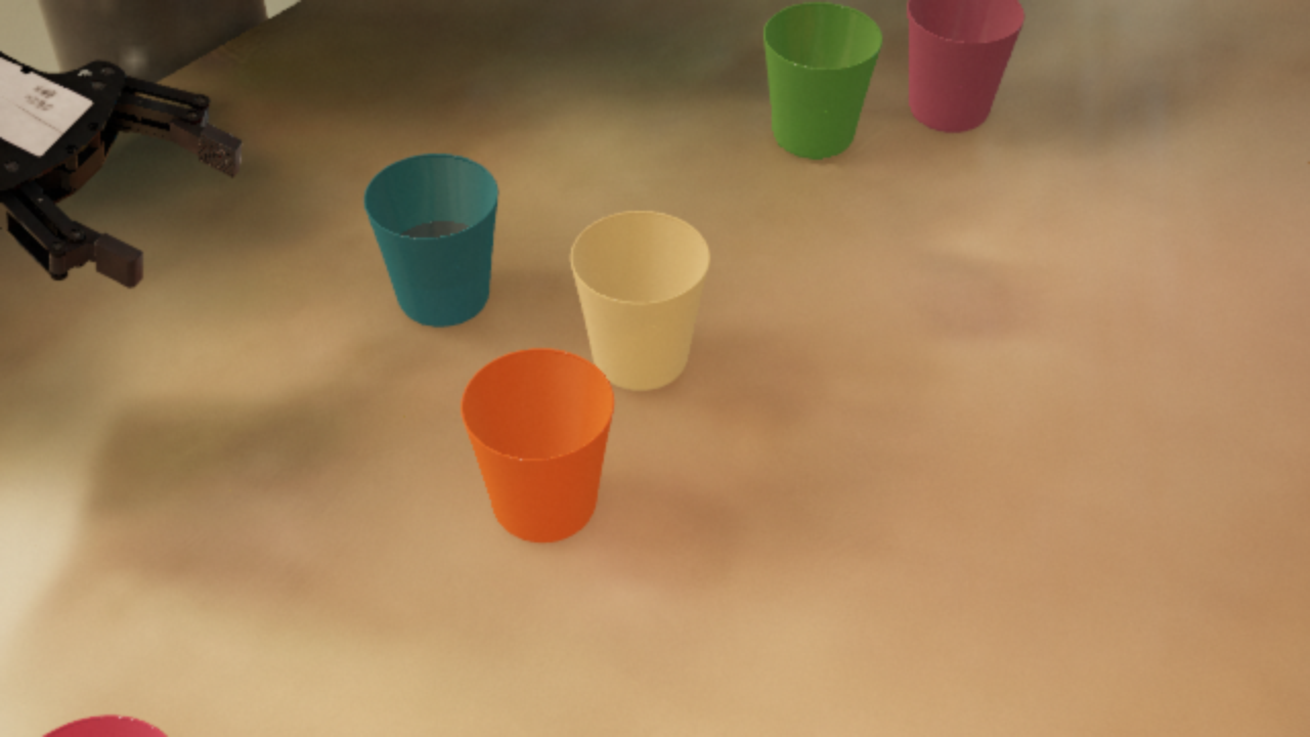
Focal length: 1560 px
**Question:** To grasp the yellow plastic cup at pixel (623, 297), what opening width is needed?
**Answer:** 0.068 m

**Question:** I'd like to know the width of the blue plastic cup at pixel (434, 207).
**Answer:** 0.068 m

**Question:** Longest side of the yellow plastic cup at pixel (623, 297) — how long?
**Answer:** 0.105 m

